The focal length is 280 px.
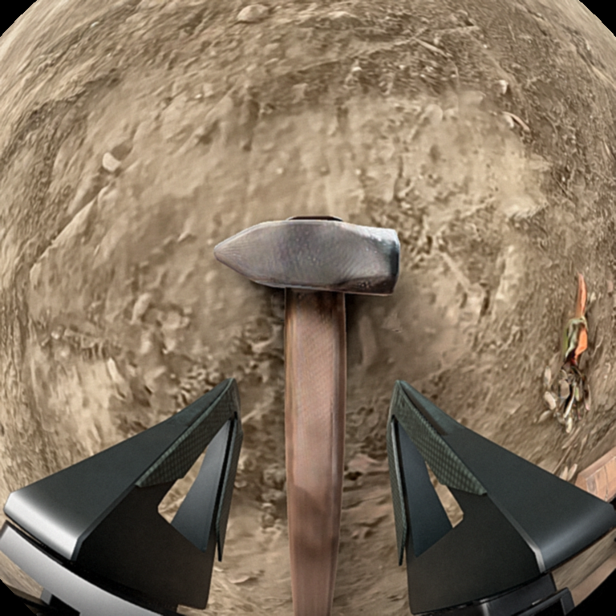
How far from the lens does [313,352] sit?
0.12 metres

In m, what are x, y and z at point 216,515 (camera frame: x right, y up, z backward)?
(-0.029, -0.065, -0.069)

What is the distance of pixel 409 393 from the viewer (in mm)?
82

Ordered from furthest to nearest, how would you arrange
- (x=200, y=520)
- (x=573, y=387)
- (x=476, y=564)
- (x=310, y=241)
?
(x=573, y=387), (x=310, y=241), (x=200, y=520), (x=476, y=564)

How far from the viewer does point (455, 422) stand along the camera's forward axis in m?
0.06

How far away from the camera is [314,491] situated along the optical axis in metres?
0.12

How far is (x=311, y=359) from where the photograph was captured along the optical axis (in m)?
0.12

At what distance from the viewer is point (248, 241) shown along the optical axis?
0.367 ft

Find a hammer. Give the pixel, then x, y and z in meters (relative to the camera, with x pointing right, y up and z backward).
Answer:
[313,346], at (0.002, -0.016, -0.117)

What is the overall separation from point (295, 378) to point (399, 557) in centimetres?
8.1

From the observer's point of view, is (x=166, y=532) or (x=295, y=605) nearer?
(x=166, y=532)

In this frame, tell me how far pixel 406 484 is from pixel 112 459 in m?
0.08

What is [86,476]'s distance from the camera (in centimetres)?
3.4

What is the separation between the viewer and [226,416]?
8.0 centimetres

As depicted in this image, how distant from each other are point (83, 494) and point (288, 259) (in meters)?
0.10

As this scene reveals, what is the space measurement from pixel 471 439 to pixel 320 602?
19.1 centimetres

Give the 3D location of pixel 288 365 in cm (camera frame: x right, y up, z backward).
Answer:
(-0.8, -2.5, -12.0)

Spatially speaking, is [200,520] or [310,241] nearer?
[200,520]
